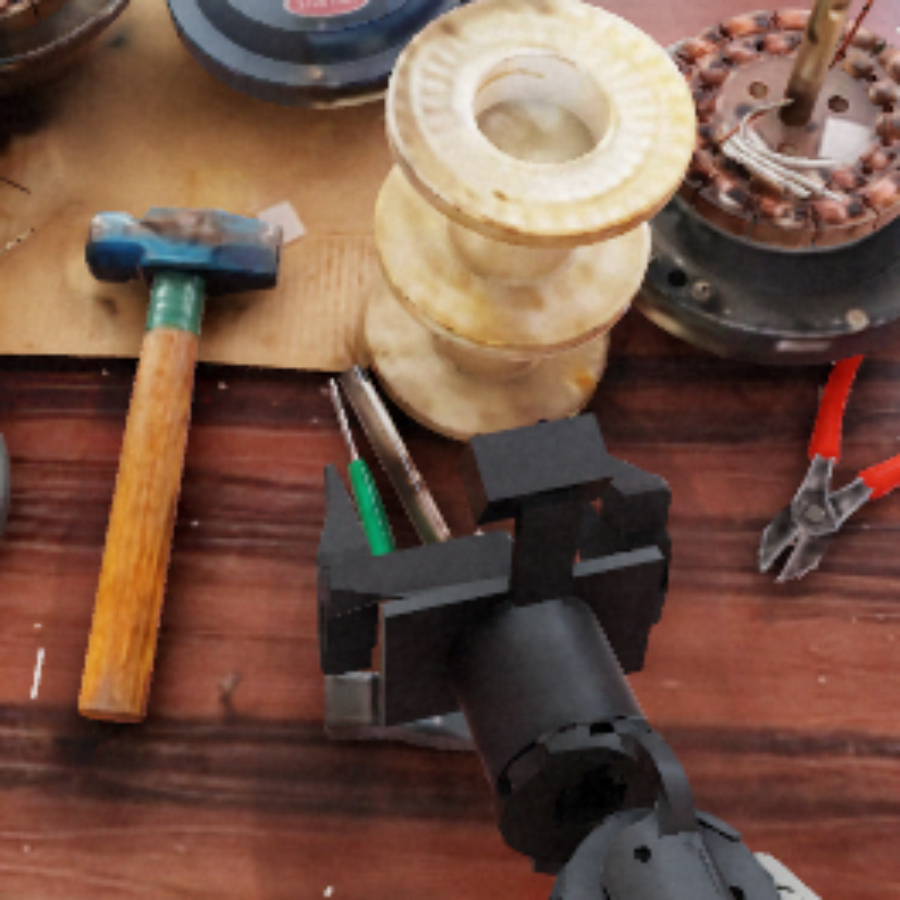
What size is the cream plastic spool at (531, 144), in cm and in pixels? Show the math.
True size ≈ 15.2 cm
Edges: (464, 347), (579, 2)
Size in the image = √((579 - 464)² + (347 - 2)²) = 364 px
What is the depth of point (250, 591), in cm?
69.2
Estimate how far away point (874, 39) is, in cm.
69.5
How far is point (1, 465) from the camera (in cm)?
71.6
